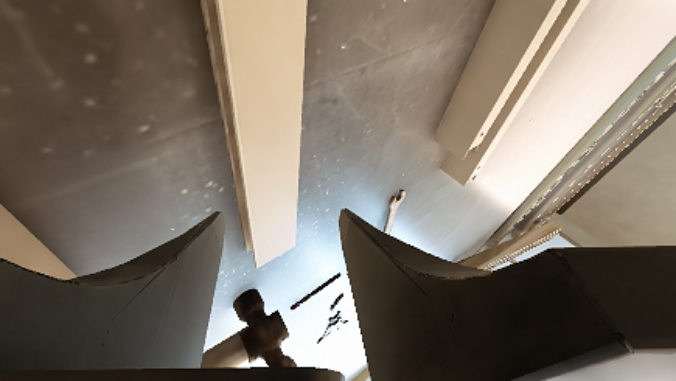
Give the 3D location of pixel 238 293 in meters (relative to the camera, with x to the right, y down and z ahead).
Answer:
(-0.101, 0.098, 0.303)

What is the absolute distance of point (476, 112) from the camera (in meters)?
0.30

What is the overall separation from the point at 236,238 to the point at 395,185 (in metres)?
0.21

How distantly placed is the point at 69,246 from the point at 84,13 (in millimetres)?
116

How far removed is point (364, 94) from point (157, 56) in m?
0.14

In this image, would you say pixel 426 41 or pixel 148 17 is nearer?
pixel 148 17

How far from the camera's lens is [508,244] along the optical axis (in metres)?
1.65

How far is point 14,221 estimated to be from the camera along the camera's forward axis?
109mm

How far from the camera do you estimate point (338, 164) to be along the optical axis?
259mm

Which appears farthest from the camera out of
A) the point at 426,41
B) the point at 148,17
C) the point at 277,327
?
the point at 277,327

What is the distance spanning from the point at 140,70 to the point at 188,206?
90mm

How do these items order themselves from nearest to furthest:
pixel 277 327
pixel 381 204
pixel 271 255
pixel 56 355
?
pixel 56 355, pixel 271 255, pixel 277 327, pixel 381 204

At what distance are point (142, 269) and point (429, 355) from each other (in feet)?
0.23

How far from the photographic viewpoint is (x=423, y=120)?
0.31 metres

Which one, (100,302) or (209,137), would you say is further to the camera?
(209,137)

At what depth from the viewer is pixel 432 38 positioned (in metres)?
0.23

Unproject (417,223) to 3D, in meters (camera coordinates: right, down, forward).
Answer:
(0.122, 0.049, 0.566)

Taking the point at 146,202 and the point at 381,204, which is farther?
the point at 381,204

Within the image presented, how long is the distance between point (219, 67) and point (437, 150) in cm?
30.6

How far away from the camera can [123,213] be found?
148 mm

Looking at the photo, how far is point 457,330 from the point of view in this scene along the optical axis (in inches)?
2.43

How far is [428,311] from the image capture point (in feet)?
0.24

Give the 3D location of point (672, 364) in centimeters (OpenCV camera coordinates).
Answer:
(3.3, 1.7, 4.1)
